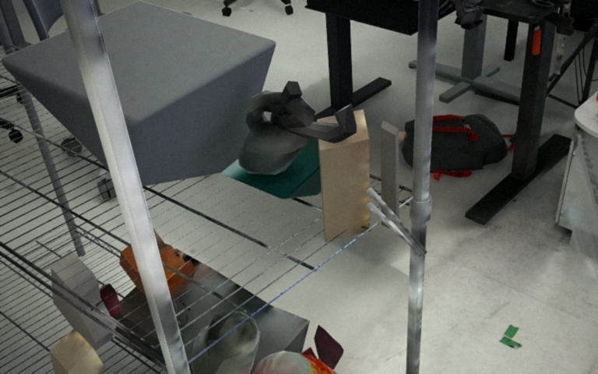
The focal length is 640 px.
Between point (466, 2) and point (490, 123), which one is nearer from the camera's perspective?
point (466, 2)

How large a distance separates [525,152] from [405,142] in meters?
0.445

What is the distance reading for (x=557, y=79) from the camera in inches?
91.30

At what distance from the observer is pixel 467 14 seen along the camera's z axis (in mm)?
1654

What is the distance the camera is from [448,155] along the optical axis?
2280mm

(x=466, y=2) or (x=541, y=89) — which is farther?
(x=541, y=89)

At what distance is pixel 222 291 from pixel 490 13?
3.221 ft

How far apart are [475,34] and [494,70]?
0.954ft

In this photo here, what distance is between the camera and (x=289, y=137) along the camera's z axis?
2.940 ft

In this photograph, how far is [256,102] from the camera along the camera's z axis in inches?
36.39

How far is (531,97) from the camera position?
1979 mm

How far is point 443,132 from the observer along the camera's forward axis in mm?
2358

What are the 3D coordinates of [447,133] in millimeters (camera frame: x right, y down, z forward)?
(543, -195, 2347)

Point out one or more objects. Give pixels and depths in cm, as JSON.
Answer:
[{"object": "backpack", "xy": [476, 142], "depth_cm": 231.5}]

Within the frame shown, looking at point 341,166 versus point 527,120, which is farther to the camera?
point 527,120

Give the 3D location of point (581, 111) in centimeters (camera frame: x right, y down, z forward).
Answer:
(74.6, -20.1, 169.4)

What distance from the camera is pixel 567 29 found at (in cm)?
169.3

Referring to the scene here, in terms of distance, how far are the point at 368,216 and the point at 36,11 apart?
1534 millimetres
